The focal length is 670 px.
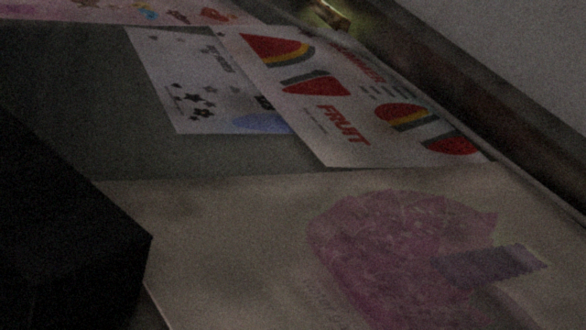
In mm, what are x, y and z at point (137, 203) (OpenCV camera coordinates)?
(-77, 19, 332)

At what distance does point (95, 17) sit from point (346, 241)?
28.4cm

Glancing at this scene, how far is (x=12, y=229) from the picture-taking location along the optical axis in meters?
0.251

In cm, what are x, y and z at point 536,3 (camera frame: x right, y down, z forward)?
(18.7, -12.4, 51.7)

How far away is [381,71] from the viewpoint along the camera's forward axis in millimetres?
584

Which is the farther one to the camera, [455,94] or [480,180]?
[455,94]

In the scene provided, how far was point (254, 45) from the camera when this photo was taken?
0.545m

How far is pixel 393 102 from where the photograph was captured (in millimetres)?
536

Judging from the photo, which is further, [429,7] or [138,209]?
[429,7]

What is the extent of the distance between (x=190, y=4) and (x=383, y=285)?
356mm

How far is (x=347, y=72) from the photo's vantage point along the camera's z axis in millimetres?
558

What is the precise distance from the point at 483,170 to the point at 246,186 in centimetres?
18.9

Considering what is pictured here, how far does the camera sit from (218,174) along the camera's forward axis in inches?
15.09

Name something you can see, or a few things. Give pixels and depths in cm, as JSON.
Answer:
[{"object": "small brown clip", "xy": [327, 14], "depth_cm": 65.0}, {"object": "watermelon print sheet", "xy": [370, 132], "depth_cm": 47.8}]

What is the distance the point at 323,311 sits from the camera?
0.305 metres

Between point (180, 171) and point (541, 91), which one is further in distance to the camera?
point (541, 91)

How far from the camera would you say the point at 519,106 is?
1.643 feet

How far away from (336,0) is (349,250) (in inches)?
14.90
